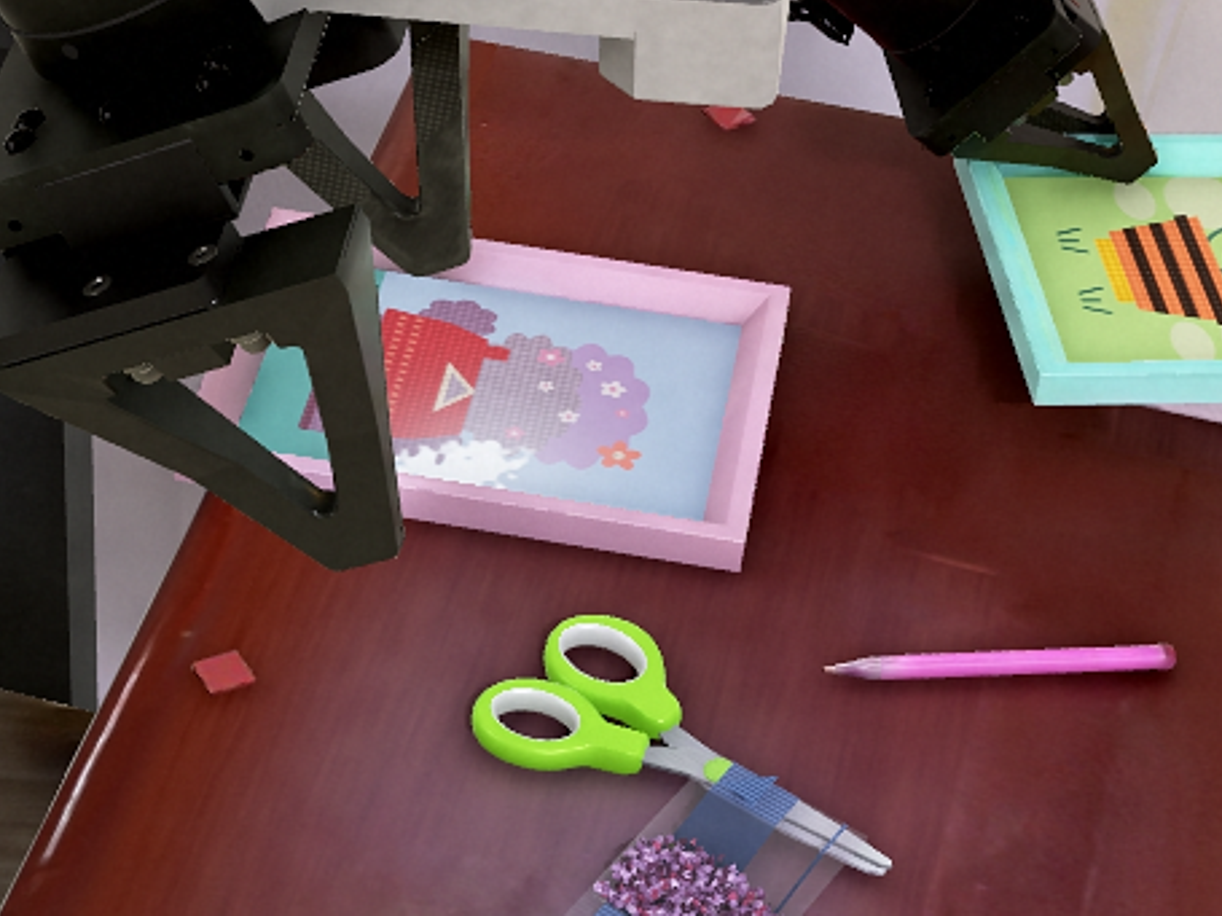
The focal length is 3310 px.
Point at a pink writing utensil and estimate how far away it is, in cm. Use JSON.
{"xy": [1008, 659], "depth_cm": 100.3}
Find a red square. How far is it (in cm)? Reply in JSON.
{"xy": [229, 670], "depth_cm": 98.7}
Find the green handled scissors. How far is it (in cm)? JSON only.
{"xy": [656, 705], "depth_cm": 97.5}
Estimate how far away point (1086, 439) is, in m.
1.10
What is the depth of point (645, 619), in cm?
101.9
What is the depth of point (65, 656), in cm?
156.6
